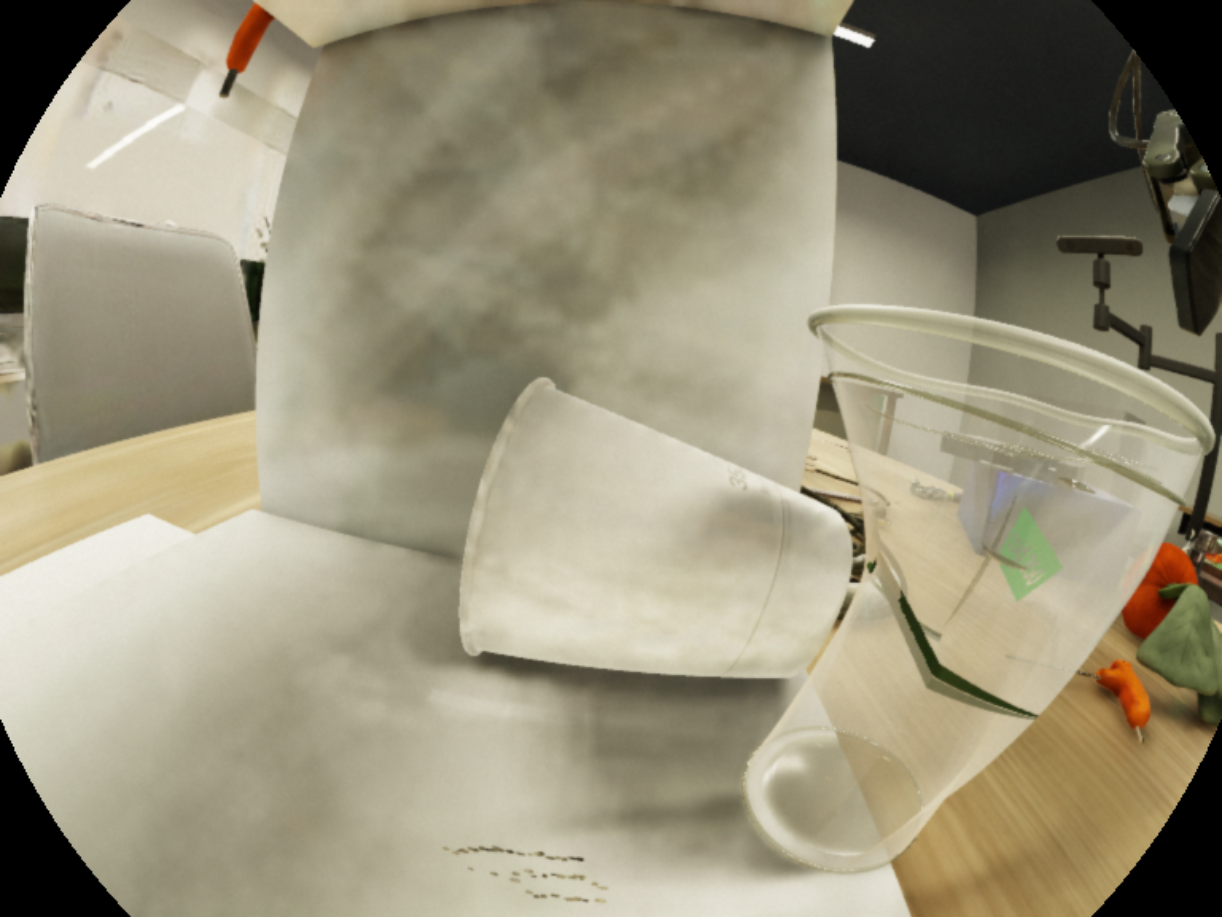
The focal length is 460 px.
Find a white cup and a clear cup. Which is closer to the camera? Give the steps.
White cup: at (646, 508), depth ≈ 11.6 cm
Clear cup: at (1070, 513), depth ≈ 3.1 cm
Compare the depths: 3.1 < 11.6
Closer: clear cup
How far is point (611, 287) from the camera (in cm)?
17.8
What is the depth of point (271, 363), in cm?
19.5
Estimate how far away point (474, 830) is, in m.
0.075
